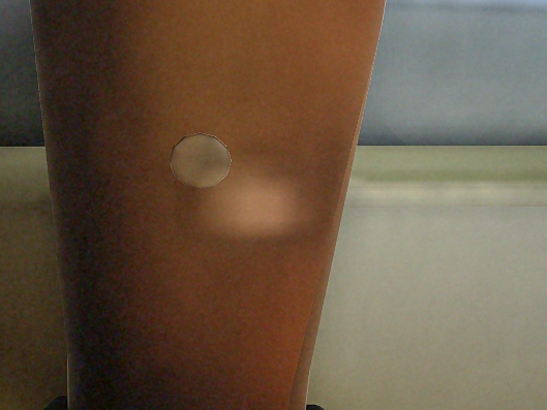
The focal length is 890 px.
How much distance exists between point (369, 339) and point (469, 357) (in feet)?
0.051

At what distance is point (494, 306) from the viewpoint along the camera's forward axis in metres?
0.126

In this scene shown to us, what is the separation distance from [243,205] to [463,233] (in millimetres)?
47

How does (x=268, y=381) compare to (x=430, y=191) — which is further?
(x=430, y=191)

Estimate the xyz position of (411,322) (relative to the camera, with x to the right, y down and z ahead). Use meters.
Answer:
(0.019, 0.017, 0.126)

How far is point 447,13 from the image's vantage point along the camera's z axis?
0.404ft

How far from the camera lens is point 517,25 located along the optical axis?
125mm

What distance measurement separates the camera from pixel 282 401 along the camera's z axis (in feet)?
0.318

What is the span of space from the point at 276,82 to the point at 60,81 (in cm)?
1.9

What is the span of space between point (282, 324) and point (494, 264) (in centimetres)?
4.3

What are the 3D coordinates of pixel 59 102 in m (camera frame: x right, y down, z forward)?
(-0.019, -0.009, 0.079)

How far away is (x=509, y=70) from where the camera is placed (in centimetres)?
12.8

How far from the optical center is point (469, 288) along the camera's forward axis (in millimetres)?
124

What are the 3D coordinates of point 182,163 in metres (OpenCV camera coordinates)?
(-0.008, -0.004, 0.079)

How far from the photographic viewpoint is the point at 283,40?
0.245ft

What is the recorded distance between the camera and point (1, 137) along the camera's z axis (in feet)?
0.418

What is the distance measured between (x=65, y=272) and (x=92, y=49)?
0.083 feet

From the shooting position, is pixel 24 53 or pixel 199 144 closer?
pixel 199 144

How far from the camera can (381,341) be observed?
5.02 inches

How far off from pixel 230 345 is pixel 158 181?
20mm
